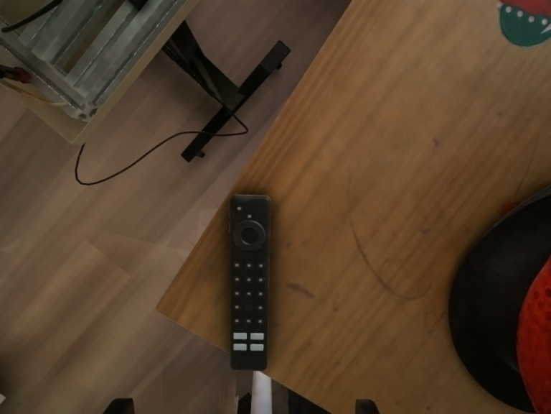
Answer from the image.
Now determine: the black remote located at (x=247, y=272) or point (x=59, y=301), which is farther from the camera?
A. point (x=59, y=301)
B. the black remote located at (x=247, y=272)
A. point (x=59, y=301)
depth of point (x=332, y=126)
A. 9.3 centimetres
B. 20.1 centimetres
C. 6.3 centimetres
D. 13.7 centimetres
B. 20.1 centimetres
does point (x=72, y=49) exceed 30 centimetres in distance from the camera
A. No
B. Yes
B. Yes
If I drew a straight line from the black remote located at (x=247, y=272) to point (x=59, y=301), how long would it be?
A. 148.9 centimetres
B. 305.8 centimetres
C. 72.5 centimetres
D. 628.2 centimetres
A. 148.9 centimetres
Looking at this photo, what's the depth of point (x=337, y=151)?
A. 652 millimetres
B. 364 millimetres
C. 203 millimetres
C. 203 millimetres
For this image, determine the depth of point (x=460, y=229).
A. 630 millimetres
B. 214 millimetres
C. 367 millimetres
B. 214 millimetres
